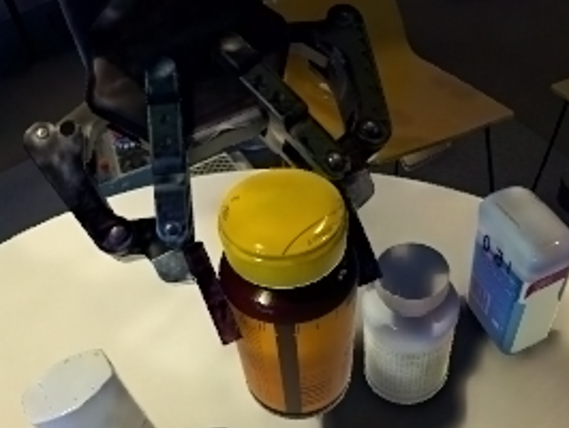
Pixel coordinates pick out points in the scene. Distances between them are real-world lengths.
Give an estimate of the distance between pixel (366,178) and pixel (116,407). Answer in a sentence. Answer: The vector from pixel (366,178) to pixel (116,407) has a length of 5.8 inches.
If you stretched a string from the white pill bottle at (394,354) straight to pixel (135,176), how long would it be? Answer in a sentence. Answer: distance from the white pill bottle at (394,354) to pixel (135,176) is roughly 65.8 inches
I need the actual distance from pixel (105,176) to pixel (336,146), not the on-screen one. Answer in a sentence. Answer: Between pixel (105,176) and pixel (336,146), the distance is 69.6 inches.
